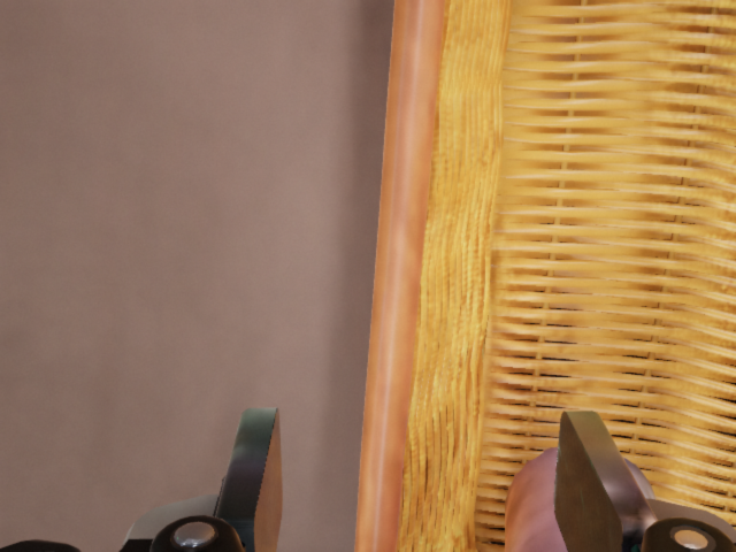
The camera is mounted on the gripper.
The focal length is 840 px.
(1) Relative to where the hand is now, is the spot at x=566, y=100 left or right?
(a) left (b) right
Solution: b
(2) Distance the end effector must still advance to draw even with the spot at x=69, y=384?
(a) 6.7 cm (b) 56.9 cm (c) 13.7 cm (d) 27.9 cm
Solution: c
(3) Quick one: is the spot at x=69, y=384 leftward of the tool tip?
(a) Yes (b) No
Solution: a
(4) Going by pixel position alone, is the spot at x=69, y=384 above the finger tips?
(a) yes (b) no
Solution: a
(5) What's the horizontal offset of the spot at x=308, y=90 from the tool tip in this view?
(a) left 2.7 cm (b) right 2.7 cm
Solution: a
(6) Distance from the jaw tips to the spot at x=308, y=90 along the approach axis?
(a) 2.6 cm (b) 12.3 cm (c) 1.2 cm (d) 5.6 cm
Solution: b
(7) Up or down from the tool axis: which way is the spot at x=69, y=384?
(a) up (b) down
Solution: b
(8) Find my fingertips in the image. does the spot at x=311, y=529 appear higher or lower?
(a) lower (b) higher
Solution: a
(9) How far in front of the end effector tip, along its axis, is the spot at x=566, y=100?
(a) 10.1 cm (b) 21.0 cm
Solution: a
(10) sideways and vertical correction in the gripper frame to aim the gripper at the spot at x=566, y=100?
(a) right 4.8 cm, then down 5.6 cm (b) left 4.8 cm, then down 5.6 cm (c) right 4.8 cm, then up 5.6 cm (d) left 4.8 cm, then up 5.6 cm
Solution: c
